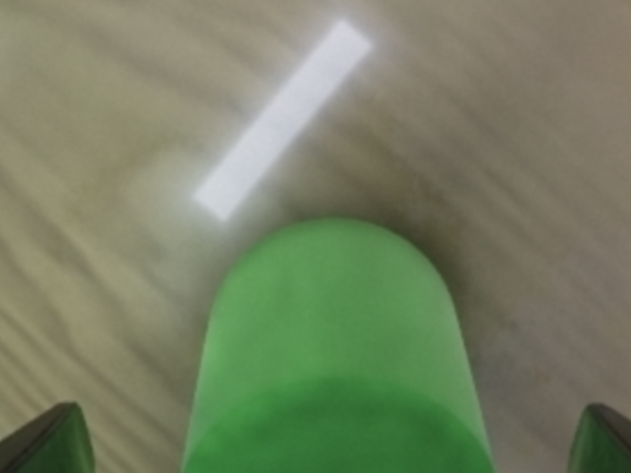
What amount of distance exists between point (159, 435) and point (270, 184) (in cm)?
7.1

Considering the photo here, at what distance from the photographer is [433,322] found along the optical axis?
0.374ft

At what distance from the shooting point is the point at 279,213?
163 millimetres

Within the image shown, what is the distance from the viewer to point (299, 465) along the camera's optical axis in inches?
3.25

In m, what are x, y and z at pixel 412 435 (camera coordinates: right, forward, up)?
(0.012, 0.082, -0.024)

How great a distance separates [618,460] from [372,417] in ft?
0.109

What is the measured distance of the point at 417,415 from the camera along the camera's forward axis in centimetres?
8.1

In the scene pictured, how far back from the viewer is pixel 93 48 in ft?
0.520

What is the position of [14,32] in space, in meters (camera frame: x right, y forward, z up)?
(-0.076, 0.158, 0.051)

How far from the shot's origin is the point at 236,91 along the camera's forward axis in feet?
0.523

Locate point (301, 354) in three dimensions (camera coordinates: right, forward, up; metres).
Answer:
(-0.002, 0.089, -0.015)

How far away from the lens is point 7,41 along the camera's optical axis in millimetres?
158

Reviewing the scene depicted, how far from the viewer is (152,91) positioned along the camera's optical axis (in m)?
0.160

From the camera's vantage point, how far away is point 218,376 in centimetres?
9.9
